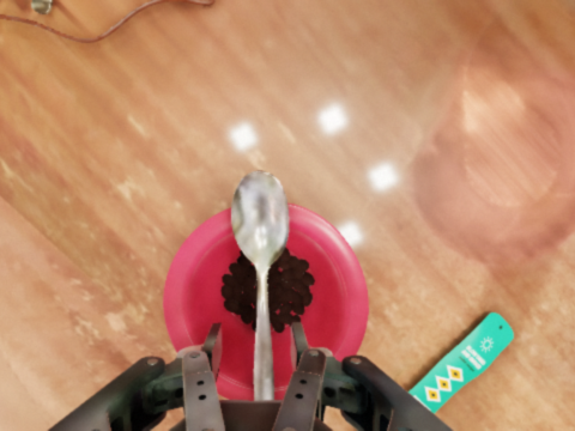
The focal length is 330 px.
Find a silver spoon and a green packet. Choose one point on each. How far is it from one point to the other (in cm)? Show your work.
Silver spoon: pixel (268, 204), depth ≈ 22.6 cm
Green packet: pixel (449, 377), depth ≈ 28.1 cm
Difference across the image ≈ 21.5 cm
Depth difference = 28.1 − 22.6 = 5.5 cm
Straight-line distance = √(difference across the image² + depth difference²) = √(21.5² + 5.5²) = 22.2 cm
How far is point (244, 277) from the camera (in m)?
0.280
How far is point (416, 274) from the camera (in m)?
0.286
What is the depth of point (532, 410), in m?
0.296
